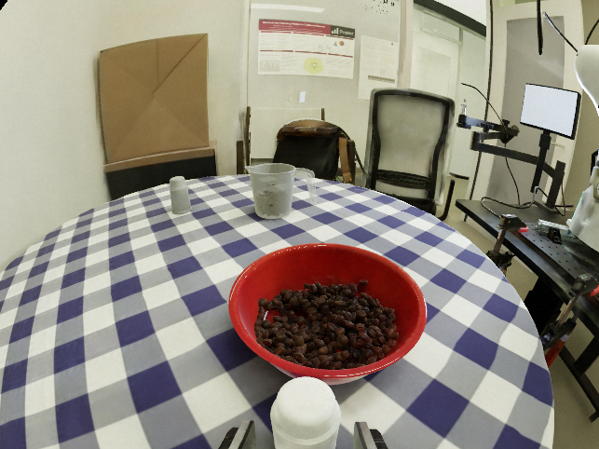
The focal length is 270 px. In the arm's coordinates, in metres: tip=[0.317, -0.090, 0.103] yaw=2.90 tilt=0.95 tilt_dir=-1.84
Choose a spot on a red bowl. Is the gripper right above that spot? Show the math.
Red bowl: pixel (335, 262)
Spot straight below the gripper: (305, 442)
Offset right in the picture ~ 0.029 m
Offset up in the picture ~ 0.174 m
Picture right, in the arm's axes = (cos(yaw), sin(yaw)) = (cos(2.90), sin(2.90)) = (-0.971, 0.239)
Picture up, in the arm's axes = (-sin(yaw), cos(yaw)) = (-0.239, -0.971)
Move = offset right * picture right + offset up * picture up = 0.029 * (-0.971, 0.239) + 0.174 * (-0.239, -0.971) = (-0.070, -0.162) m
New position = tip + move = (0.317, -0.090) + (-0.070, -0.162) = (0.247, -0.252) m
Distance to move = sqrt((-0.070)**2 + (-0.162)**2) = 0.176 m
Lined up (within 0.02 m)? 0.176 >= 0.02, so no
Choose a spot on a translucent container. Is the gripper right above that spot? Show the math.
Translucent container: pixel (272, 205)
Spot straight below the gripper: (305, 442)
Offset right in the picture ~ -0.064 m
Offset up in the picture ~ 0.362 m
Picture right, in the arm's axes = (cos(yaw), sin(yaw)) = (cos(2.90), sin(2.90)) = (-0.971, 0.239)
Picture up, in the arm's axes = (-sin(yaw), cos(yaw)) = (-0.239, -0.971)
Move = offset right * picture right + offset up * picture up = -0.064 * (-0.971, 0.239) + 0.362 * (-0.239, -0.971) = (-0.024, -0.367) m
New position = tip + move = (0.317, -0.090) + (-0.024, -0.367) = (0.293, -0.457) m
Distance to move = sqrt((-0.024)**2 + (-0.367)**2) = 0.368 m
Lined up (within 0.02 m)? 0.368 >= 0.02, so no
